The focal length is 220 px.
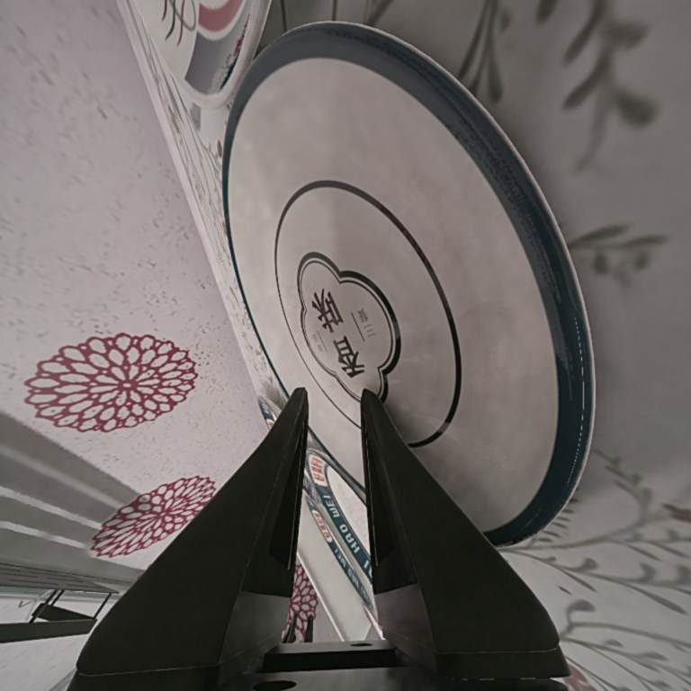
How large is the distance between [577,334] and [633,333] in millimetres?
22

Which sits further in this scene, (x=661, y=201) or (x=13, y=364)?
(x=13, y=364)

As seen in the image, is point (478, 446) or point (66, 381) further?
point (66, 381)

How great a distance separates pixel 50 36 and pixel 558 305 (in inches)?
14.48

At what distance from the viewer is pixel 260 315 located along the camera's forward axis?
0.532 feet

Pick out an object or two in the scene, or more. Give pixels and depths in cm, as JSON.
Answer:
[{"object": "white plate", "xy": [334, 117], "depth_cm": 5.0}]

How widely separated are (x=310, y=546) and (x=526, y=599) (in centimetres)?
57.6

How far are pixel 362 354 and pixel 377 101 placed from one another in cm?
7.3

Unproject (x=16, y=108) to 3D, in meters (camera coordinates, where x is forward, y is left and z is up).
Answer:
(0.170, 0.258, 0.186)

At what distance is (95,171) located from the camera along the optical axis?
8.21 inches

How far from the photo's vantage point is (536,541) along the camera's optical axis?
71 mm

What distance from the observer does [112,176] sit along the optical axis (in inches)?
8.53

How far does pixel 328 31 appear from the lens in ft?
0.122

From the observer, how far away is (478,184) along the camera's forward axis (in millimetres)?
32

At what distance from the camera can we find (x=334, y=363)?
0.388 ft

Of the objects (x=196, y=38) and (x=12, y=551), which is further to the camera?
(x=12, y=551)

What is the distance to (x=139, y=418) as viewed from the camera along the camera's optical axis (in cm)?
35.4

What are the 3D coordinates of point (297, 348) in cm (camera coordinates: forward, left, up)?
(15.3, 3.4, -0.2)
